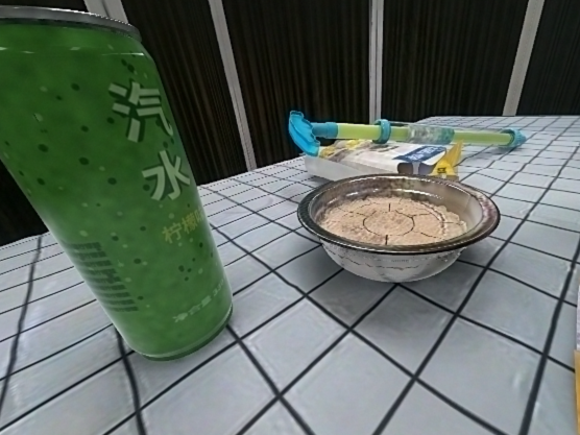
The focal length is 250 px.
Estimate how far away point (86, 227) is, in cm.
8.8
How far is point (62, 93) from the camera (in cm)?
7.2
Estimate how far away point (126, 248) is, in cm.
9.5
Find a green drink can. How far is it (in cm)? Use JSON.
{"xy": [129, 197], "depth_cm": 9.0}
